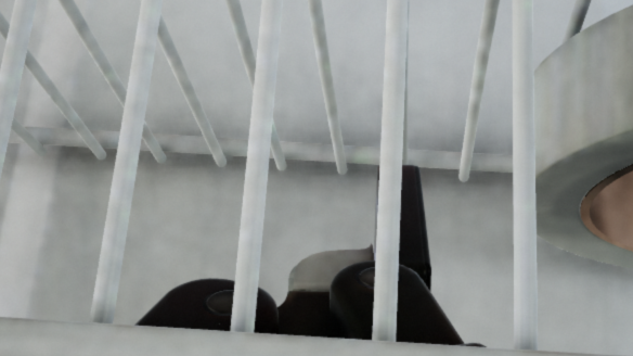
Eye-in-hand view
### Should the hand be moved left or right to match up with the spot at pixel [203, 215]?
left

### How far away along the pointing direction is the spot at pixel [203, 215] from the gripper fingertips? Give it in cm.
4.7 centimetres

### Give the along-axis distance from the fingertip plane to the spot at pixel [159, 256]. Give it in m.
0.041 metres

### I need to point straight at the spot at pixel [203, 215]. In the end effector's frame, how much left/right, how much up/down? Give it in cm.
left: 6.5 centimetres / down: 2.2 centimetres

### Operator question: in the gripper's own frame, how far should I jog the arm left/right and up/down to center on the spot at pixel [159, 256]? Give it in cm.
left: 7.4 centimetres / down: 2.9 centimetres

